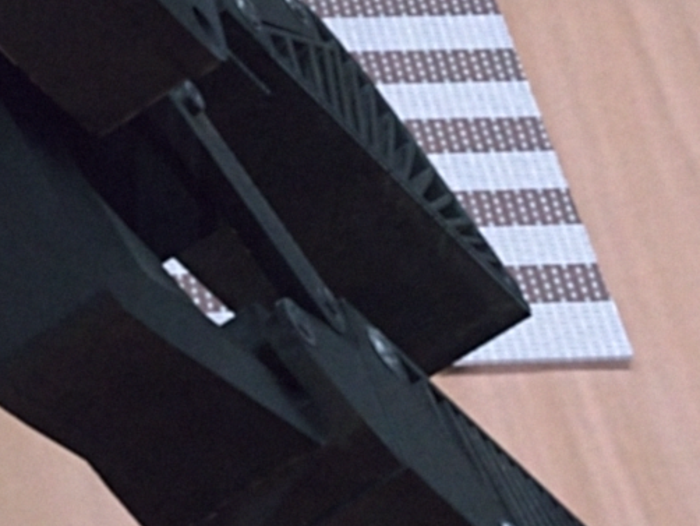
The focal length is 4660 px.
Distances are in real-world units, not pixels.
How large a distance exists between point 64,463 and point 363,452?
0.23m

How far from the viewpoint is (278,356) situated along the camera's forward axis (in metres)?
0.45

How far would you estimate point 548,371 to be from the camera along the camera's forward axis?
0.70 meters

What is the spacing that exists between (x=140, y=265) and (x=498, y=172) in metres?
0.32

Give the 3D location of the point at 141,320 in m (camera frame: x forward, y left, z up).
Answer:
(0.421, 0.019, -0.005)

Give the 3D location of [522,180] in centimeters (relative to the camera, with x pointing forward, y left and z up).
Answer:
(74.7, -2.8, 1.3)

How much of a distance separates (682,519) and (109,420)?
0.25 meters

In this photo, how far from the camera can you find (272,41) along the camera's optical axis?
0.52 m

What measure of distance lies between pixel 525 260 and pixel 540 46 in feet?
0.24

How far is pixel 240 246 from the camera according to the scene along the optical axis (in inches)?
20.81

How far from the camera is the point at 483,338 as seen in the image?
55.2 cm

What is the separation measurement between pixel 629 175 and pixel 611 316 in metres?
0.05

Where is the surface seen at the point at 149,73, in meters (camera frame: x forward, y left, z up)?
(0.420, 0.018, 0.017)

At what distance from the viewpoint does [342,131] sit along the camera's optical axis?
52.0cm

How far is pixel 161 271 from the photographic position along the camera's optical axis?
1.496ft

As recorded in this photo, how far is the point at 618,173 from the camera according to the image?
75.6cm

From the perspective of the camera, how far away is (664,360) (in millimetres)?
710
